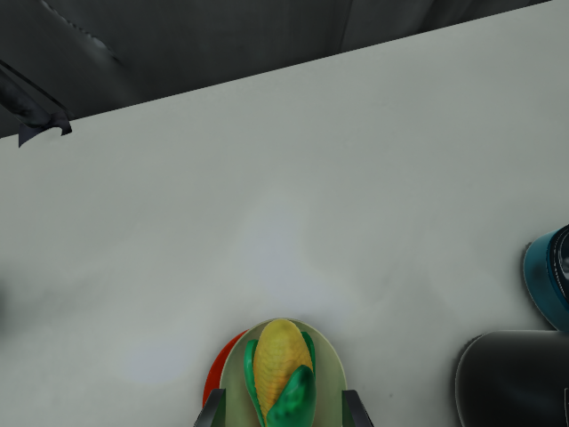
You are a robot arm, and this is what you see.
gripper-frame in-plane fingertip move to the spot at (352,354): 0.06 m right and 0.01 m down
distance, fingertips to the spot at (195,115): 0.31 m
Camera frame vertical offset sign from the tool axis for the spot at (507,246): up
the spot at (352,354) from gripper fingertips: 0.10 m
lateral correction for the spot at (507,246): 0.22 m right
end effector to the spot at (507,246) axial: 0.10 m
